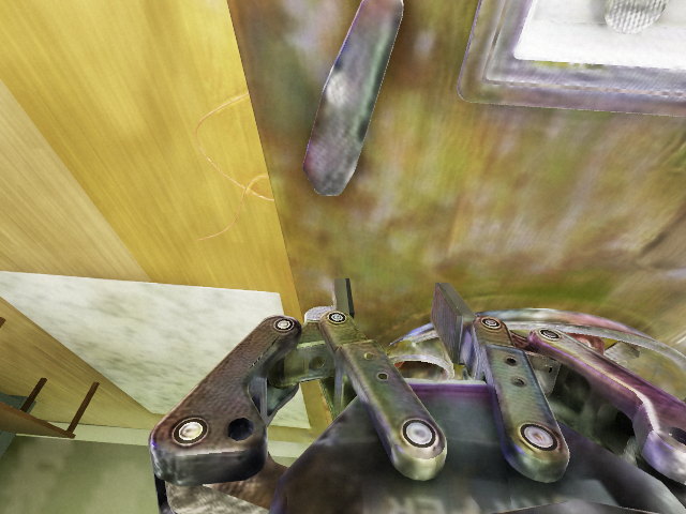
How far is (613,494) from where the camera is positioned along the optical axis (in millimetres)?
70

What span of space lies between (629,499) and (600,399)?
41 millimetres

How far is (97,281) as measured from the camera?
67.99 inches

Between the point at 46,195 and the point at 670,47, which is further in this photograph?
the point at 46,195

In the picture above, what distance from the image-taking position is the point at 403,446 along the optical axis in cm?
6.9

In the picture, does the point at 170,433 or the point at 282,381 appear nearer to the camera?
the point at 170,433

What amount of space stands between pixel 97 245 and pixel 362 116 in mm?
1733

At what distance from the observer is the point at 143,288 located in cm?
174.1

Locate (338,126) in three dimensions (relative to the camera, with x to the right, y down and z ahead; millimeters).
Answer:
(-2, -66, 177)

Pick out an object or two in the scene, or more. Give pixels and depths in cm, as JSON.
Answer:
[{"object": "dark grey elongated bar", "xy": [349, 71], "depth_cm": 15.6}]

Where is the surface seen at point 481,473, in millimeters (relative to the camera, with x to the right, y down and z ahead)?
(29, 45, 72)

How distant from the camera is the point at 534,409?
0.266 ft

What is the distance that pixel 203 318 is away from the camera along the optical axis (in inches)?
75.54

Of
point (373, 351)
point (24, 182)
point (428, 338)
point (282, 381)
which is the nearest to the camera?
point (373, 351)

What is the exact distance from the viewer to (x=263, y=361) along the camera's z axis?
9.9cm

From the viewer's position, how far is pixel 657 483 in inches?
2.89

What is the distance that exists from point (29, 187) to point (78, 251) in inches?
13.97

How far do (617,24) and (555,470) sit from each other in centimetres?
16.0
